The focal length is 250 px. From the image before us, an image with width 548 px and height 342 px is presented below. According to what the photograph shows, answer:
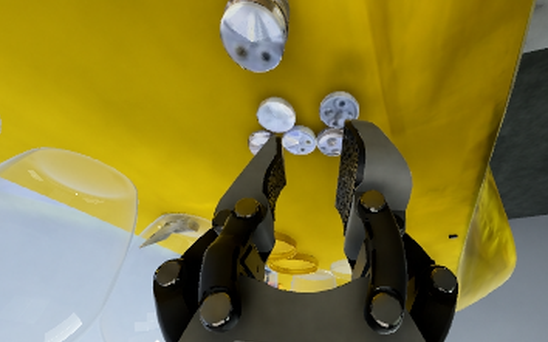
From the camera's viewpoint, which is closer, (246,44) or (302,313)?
(302,313)

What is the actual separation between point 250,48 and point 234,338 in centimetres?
10.7

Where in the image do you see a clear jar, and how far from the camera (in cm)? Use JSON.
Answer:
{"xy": [56, 248], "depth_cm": 19.2}

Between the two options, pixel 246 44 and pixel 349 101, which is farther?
pixel 349 101

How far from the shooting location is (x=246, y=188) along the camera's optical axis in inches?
4.07

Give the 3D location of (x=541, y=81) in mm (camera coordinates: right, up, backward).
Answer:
(1025, 347, -840)

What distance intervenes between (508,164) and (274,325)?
169.4cm

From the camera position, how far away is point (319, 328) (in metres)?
0.060

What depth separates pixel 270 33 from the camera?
0.358ft

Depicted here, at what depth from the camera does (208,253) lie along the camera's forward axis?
72 millimetres

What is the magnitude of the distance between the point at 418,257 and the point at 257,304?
58mm

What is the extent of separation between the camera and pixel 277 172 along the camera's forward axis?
0.374 ft

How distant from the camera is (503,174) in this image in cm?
122.7

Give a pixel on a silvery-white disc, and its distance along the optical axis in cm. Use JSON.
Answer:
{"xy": [347, 104], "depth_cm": 15.8}

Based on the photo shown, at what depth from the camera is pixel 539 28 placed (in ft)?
1.394

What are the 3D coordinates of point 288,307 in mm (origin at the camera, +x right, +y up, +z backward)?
(4, -38, -65)

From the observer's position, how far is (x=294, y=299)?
0.066 m

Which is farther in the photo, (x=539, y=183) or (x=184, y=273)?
(x=539, y=183)
